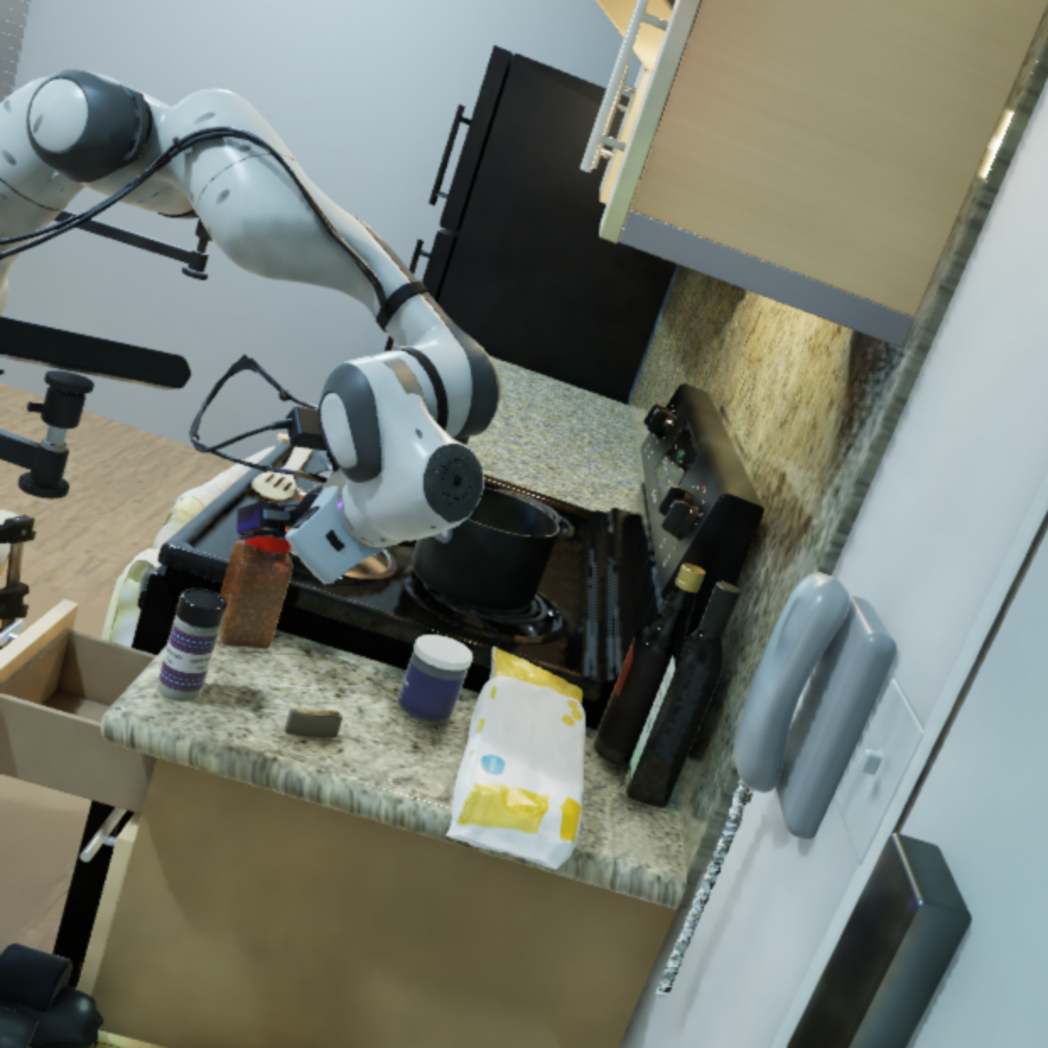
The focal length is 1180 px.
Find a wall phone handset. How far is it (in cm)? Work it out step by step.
Pixel: (834, 620)
Opposite edges: (768, 791), (855, 595)
Size in pixels = √((855 - 768)² + (791 - 595)²) = 214 px
Physical size ≈ 18.3 cm
Distance = focal length · physical size / size in pixels = 1180 · 18.3 / 214 = 100.9 cm
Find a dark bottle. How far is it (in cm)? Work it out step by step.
Pixel: (697, 675)
Opposite edges: (641, 803), (709, 634)
Size in pixels = √((709 - 641)² + (803 - 634)²) = 182 px
Physical size ≈ 21.4 cm
Distance = focal length · physical size / size in pixels = 1180 · 21.4 / 182 = 138.7 cm
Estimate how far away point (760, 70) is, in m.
1.031
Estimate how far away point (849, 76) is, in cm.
103.5
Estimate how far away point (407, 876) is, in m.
1.262
